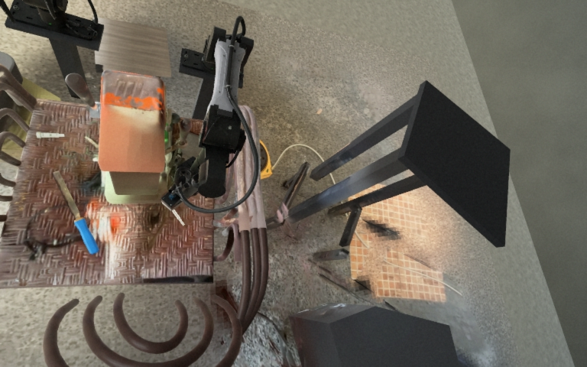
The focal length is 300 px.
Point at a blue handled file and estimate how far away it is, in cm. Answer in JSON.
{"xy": [94, 248], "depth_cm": 77.3}
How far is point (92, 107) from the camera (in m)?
0.654
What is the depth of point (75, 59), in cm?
101.9
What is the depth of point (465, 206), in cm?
66.9
